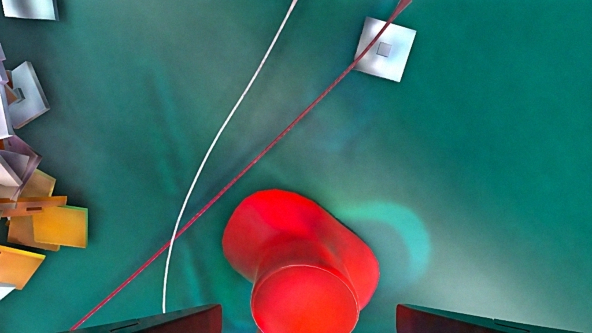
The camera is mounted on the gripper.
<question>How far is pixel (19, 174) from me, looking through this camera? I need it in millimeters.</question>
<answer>119 mm.</answer>
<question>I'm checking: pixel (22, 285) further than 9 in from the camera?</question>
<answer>No.</answer>
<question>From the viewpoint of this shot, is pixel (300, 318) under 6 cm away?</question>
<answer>No.</answer>
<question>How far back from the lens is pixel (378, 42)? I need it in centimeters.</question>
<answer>12.6 cm.</answer>
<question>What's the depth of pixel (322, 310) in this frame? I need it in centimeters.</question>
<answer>10.9 cm.</answer>
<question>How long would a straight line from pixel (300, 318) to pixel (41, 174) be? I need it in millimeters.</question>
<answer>123 mm.</answer>
